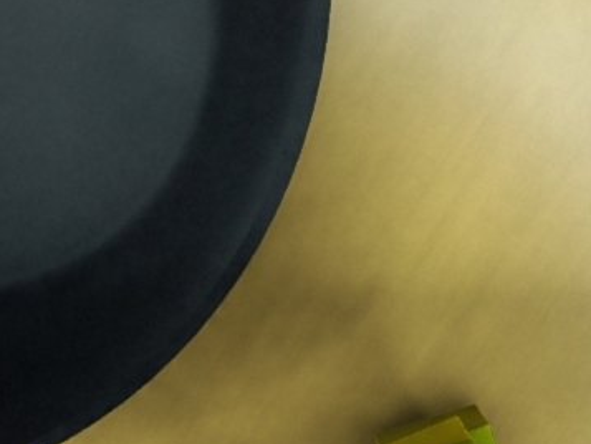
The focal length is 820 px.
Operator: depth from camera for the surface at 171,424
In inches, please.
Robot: 8.0 in
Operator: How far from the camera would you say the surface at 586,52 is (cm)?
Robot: 19.4 cm
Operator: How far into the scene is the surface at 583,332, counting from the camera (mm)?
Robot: 200 mm
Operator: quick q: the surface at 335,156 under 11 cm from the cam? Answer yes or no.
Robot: no
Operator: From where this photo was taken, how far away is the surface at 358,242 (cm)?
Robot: 19.8 cm
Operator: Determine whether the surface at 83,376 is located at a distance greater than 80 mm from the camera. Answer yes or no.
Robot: yes
